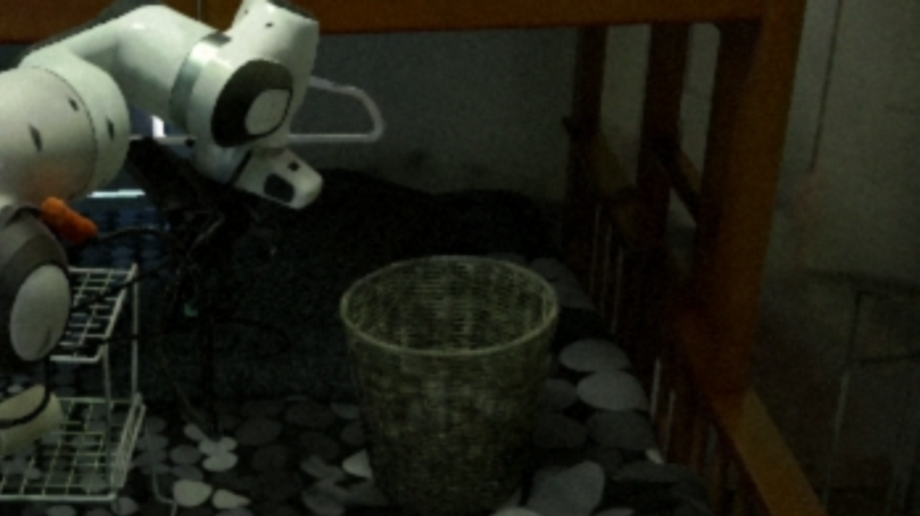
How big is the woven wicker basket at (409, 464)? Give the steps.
Physical size ≈ 36.4 cm
Edge pixels: (449, 256), (449, 515)
Size in pixels = 515 − 256 = 259 px
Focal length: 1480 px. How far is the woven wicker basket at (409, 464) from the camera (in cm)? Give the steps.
Depth = focal length × physical size ÷ size in pixels = 1480 × 36.4 ÷ 259 = 208.0 cm
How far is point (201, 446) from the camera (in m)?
2.183
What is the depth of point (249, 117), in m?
1.322
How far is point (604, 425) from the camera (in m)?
2.136
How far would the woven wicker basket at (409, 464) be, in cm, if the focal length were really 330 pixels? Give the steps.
Depth = focal length × physical size ÷ size in pixels = 330 × 36.4 ÷ 259 = 46.4 cm
